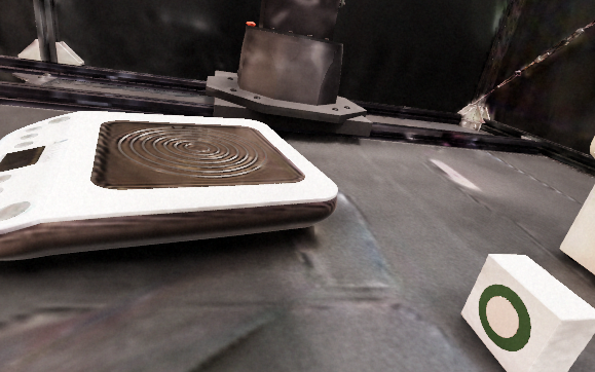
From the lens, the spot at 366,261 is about 19 cm away.
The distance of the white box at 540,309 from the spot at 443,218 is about 14 cm.
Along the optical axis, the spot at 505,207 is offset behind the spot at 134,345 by 18 cm.
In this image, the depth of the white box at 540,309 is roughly 12 cm.
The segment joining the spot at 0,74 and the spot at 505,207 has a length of 68 cm.
